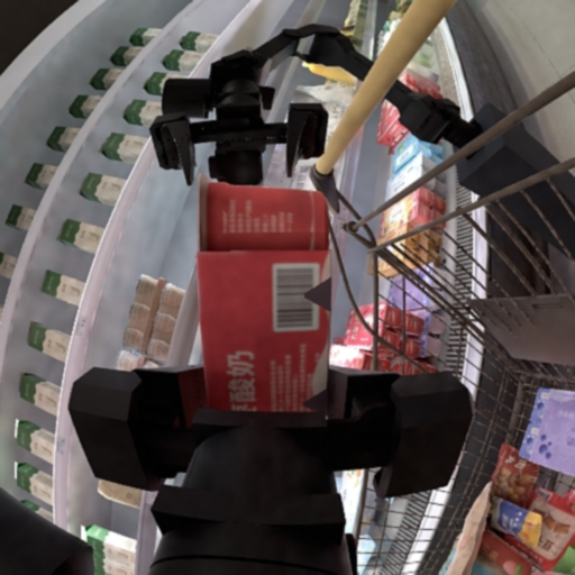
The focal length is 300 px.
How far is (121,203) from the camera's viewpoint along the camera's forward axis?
0.724m

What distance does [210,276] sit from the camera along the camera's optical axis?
0.137 metres

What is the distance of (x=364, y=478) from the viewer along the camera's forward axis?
0.392 meters

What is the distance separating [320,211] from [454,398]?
0.106 meters

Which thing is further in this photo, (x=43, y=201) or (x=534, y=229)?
(x=43, y=201)

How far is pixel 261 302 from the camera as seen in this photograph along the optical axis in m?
0.142

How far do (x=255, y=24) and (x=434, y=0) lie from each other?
1.688m

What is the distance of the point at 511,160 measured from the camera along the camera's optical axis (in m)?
0.400

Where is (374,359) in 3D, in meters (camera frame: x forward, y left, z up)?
(0.426, -0.131, -0.109)

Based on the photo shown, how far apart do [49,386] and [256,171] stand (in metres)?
0.864

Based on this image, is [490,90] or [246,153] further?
[490,90]

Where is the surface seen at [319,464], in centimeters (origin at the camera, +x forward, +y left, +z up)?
(8.6, -1.1, -5.9)

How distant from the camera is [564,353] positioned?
0.257 m

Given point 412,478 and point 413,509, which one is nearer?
point 412,478

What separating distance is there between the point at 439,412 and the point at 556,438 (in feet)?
1.516

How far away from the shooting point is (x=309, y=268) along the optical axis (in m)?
0.143

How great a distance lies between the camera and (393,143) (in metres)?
1.053
